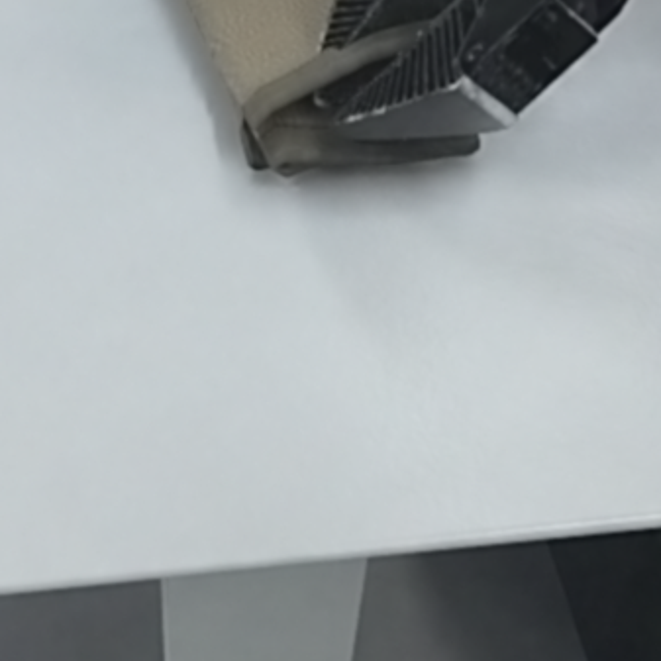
Which is the more faraway one, the surface at column 112, row 618 or the surface at column 575, row 273? -> the surface at column 112, row 618
how far is the surface at column 112, row 618 from the surface at column 24, row 322 in real life -> 87.2 cm
Of the two, the surface at column 283, row 95 and the surface at column 344, row 530, which one is farther back? -> the surface at column 283, row 95
i need the depth for the surface at column 499, row 375 -> 36.3 cm
How far from the camera would you say the surface at column 528, row 595 is? -> 123.0 cm
From the surface at column 283, row 95, how far is the surface at column 575, row 273? -> 10.4 cm
